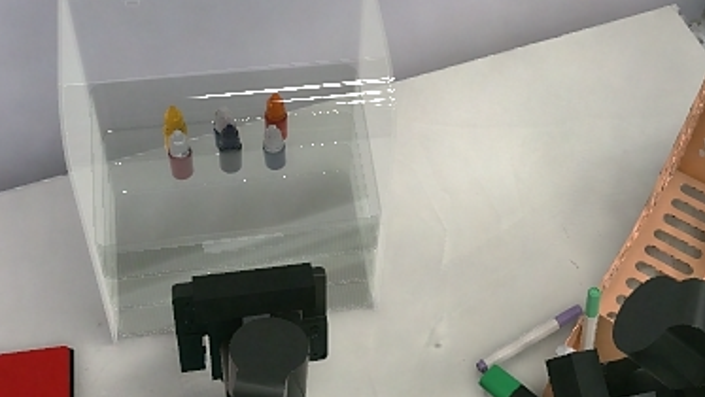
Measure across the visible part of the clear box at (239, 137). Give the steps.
Actual span ≈ 24.9 cm
Endpoints: (64, 155), (396, 122)
Span in pixels = √((396 − 64)² + (155 − 122)²) = 334 px
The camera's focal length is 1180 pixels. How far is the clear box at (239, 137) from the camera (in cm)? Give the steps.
Distance = focal length × actual span / span in pixels = 1180 × 24.9 / 334 = 88.0 cm
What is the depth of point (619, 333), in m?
0.754
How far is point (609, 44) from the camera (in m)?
1.408
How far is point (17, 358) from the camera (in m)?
1.070
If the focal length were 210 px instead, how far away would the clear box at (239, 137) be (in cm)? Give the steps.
Distance = focal length × actual span / span in pixels = 210 × 24.9 / 334 = 15.7 cm
